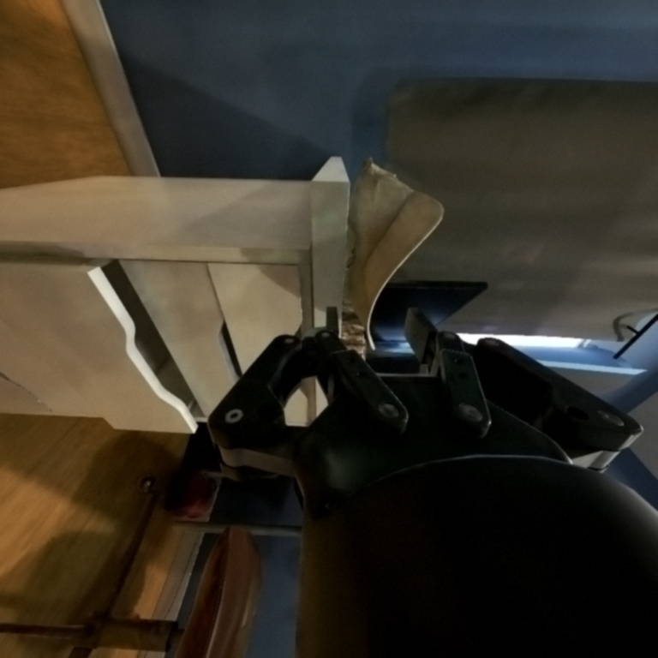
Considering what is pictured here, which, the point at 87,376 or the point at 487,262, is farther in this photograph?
the point at 487,262

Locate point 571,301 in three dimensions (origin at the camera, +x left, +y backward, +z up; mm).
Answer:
(-1064, -1037, 122)

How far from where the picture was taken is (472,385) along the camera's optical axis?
84 millimetres

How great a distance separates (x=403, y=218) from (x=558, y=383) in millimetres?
175

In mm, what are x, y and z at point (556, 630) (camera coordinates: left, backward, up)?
(-23, -24, -30)

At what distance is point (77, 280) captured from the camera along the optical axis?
0.249 meters

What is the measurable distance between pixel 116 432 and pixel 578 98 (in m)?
1.733

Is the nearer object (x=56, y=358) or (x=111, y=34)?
(x=56, y=358)

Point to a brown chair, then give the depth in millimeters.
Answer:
(231,625), 699 millimeters

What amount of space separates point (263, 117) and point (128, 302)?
712mm

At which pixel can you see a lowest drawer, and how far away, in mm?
(14, 393), 441 mm

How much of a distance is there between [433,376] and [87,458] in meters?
1.079

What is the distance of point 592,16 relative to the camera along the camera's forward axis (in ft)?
2.017

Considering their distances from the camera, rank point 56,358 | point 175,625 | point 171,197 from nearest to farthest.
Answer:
1. point 56,358
2. point 171,197
3. point 175,625

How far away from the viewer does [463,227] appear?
2.802 ft

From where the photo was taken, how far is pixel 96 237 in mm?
272

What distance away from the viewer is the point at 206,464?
3.873 ft

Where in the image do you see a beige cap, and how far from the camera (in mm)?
(379, 218), 225 mm

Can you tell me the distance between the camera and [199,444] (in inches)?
48.16

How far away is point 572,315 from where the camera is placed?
1.107 metres
